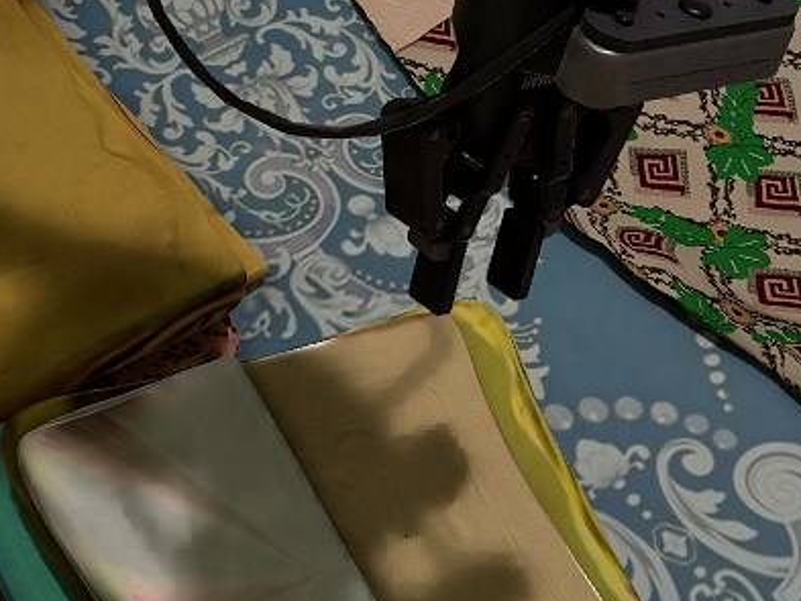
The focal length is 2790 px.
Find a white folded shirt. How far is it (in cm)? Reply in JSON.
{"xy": [186, 524], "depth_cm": 131.8}
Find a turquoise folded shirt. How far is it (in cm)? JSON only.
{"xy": [9, 538], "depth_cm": 132.6}
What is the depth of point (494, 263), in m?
1.269
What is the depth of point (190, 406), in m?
1.356
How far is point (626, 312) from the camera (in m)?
1.578
